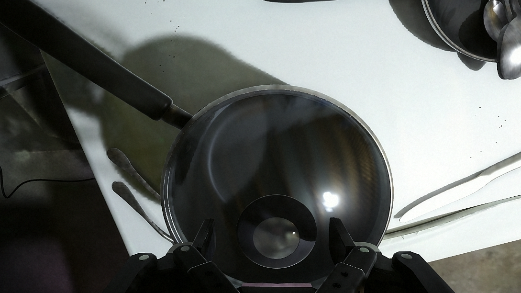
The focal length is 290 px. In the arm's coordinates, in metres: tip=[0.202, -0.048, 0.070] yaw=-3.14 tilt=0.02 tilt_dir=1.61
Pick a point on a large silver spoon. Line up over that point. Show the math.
Large silver spoon: at (515, 58)
Where the gripper would land: (271, 217)
Offset right in the image ≈ 0.248 m
Offset up in the image ≈ 0.123 m
Image right, in the arm's axes = (cos(yaw), sin(yaw)) = (cos(-3.14), sin(-3.14)) = (-1.000, -0.002)
Image up, in the arm's axes = (-sin(yaw), cos(yaw)) = (0.002, -1.000)
Move = offset right × image right + offset up × image up = 0.248 × (-1.000, -0.002) + 0.123 × (0.002, -1.000) = (-0.248, -0.123) m
Target = tip + move = (0.202, -0.048) + (-0.248, -0.123) = (-0.046, -0.171) m
Distance to move = √((-0.248)² + (-0.123)²) = 0.277 m
Already lined up (within 0.02 m)? 0.277 ≥ 0.02, so no
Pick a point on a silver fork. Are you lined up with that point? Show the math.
Silver fork: at (113, 156)
Where the gripper would land: (271, 217)
Offset right in the image ≈ -0.192 m
Offset up in the image ≈ 0.009 m
Image right, in the arm's axes = (cos(yaw), sin(yaw)) = (cos(-3.14), sin(-3.14)) = (-1.000, -0.002)
Image up, in the arm's axes = (-sin(yaw), cos(yaw)) = (0.002, -1.000)
Move = offset right × image right + offset up × image up = -0.192 × (-1.000, -0.002) + 0.009 × (0.002, -1.000) = (0.192, -0.009) m
Target = tip + move = (0.202, -0.048) + (0.192, -0.009) = (0.394, -0.057) m
Distance to move = √(0.192² + (-0.009)²) = 0.192 m
Lined up (within 0.02 m)? 0.192 ≥ 0.02, so no
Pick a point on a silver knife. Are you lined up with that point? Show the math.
Silver knife: at (457, 193)
Where the gripper would land: (271, 217)
Offset right in the image ≈ 0.239 m
Offset up in the image ≈ -0.036 m (as if seen from straight overhead; perspective puts the point's pixel above the landing spot)
Image right, in the arm's axes = (cos(yaw), sin(yaw)) = (cos(-3.14), sin(-3.14)) = (-1.000, -0.002)
Image up, in the arm's axes = (-sin(yaw), cos(yaw)) = (0.002, -1.000)
Move = offset right × image right + offset up × image up = 0.239 × (-1.000, -0.002) + (-0.036) × (0.002, -1.000) = (-0.239, 0.036) m
Target = tip + move = (0.202, -0.048) + (-0.239, 0.036) = (-0.037, -0.012) m
Distance to move = √((-0.239)² + 0.036²) = 0.242 m
Lined up (within 0.02 m)? 0.242 ≥ 0.02, so no
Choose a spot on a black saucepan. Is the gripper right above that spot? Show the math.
Black saucepan: at (114, 78)
Where the gripper would land: (271, 217)
Offset right in the image ≈ -0.119 m
Offset up in the image ≈ 0.099 m
Image right, in the arm's axes = (cos(yaw), sin(yaw)) = (cos(-3.14), sin(-3.14)) = (-1.000, -0.002)
Image up, in the arm's axes = (-sin(yaw), cos(yaw)) = (0.002, -1.000)
Move = offset right × image right + offset up × image up = -0.119 × (-1.000, -0.002) + 0.099 × (0.002, -1.000) = (0.119, -0.099) m
Target = tip + move = (0.202, -0.048) + (0.119, -0.099) = (0.321, -0.147) m
Distance to move = √(0.119² + (-0.099)²) = 0.155 m
Lined up (within 0.02 m)? 0.155 ≥ 0.02, so no
